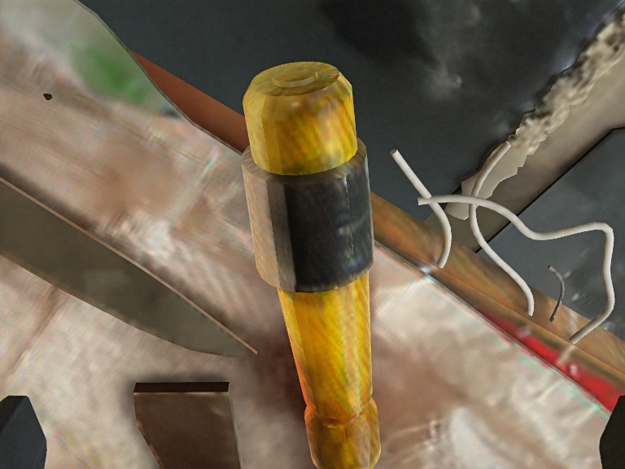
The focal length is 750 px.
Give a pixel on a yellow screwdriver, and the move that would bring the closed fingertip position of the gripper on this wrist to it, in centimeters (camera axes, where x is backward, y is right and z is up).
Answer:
[314, 129], offset (-1.0, -0.1, 4.6)

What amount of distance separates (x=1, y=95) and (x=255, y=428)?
4.08 inches

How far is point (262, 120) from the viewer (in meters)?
0.128

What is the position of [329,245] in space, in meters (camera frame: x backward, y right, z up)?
(-0.137, 0.003, -0.002)

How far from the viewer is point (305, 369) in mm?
162

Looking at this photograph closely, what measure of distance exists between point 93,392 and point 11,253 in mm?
48

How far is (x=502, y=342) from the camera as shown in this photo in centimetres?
17.8

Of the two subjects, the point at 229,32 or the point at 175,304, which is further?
the point at 229,32

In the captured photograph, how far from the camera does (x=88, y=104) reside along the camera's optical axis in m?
0.146

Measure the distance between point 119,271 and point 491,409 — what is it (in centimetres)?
9.6

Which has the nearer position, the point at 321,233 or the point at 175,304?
the point at 321,233

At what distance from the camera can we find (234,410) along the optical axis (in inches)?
7.57

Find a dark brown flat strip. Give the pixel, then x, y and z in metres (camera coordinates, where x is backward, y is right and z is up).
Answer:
(206,432), at (-0.190, -0.027, -0.051)

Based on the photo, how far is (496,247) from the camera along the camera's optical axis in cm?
52.9

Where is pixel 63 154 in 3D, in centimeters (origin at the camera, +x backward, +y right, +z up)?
(-15.2, -5.1, 1.6)

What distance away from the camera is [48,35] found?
0.138 meters

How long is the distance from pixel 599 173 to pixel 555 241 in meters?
0.058

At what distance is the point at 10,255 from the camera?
0.157 meters

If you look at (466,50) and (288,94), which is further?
(466,50)
